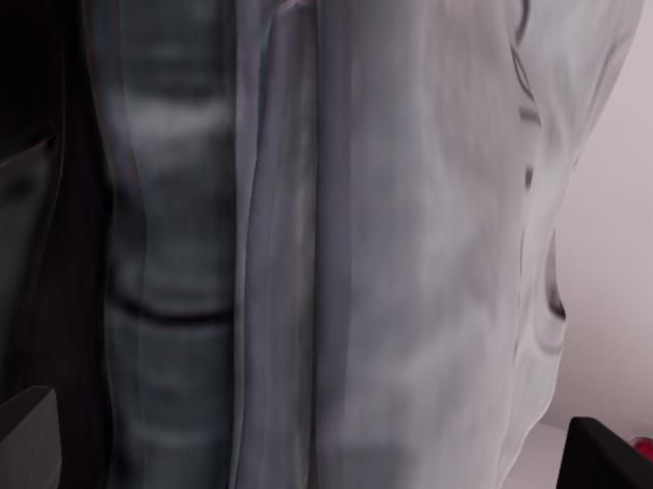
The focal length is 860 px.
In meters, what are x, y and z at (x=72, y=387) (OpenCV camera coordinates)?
(-0.075, 0.042, 0.259)

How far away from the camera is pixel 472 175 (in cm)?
19.8

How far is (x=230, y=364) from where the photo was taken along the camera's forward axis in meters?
0.243

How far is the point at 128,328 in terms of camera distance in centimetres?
23.7

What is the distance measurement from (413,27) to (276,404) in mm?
107

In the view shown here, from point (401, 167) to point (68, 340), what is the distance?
0.126m

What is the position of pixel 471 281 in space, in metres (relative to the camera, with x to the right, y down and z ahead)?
(0.034, 0.008, 0.204)

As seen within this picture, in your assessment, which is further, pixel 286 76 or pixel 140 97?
pixel 140 97

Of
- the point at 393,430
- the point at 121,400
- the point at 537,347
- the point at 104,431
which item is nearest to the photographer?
the point at 393,430

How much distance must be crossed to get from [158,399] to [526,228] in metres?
0.161

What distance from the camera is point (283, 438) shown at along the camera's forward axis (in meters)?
0.229

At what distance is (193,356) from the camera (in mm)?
237

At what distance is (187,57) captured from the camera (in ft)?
0.694

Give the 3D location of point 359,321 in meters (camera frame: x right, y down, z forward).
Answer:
(0.007, 0.016, 0.189)

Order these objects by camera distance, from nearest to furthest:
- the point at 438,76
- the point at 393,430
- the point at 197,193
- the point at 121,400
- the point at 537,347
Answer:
the point at 438,76 < the point at 393,430 < the point at 197,193 < the point at 121,400 < the point at 537,347

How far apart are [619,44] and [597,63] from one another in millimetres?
24

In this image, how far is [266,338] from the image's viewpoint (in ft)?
0.718

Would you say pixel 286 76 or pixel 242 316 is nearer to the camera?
pixel 286 76

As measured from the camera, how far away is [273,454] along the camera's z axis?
0.231 metres

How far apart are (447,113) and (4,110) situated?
10.1 cm

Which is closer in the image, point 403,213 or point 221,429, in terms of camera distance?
point 403,213

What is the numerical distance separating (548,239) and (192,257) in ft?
0.702

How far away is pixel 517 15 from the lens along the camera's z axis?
28.3cm
